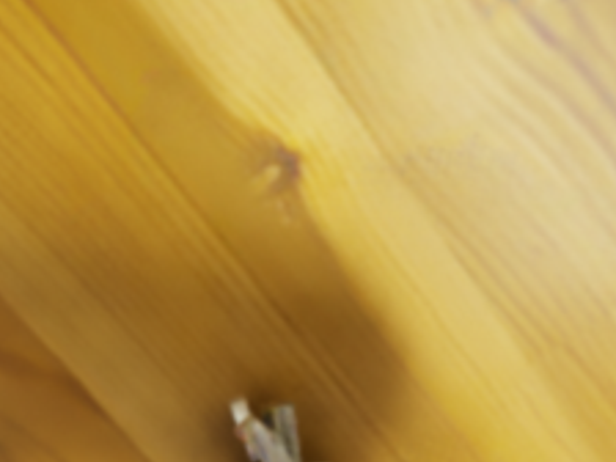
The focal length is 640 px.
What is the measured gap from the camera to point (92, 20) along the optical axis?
0.11 metres

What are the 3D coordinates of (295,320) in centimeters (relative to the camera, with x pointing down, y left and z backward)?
(1.9, 0.3, -13.1)

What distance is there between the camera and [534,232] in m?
0.13

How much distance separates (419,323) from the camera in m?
0.13

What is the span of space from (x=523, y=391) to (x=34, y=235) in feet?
0.35

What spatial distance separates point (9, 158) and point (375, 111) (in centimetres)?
7.1

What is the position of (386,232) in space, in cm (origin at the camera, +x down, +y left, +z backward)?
(0.0, -1.5, -12.9)

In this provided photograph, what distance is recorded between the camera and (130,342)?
129mm

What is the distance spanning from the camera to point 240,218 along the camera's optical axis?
0.12 metres

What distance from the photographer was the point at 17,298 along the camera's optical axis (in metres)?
0.12

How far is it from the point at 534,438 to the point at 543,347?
0.02 metres

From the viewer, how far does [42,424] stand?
13.1 cm

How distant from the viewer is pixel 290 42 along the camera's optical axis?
11.9 cm

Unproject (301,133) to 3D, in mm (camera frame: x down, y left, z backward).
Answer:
(-19, 2, -123)

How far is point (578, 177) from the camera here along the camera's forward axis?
13.1 centimetres
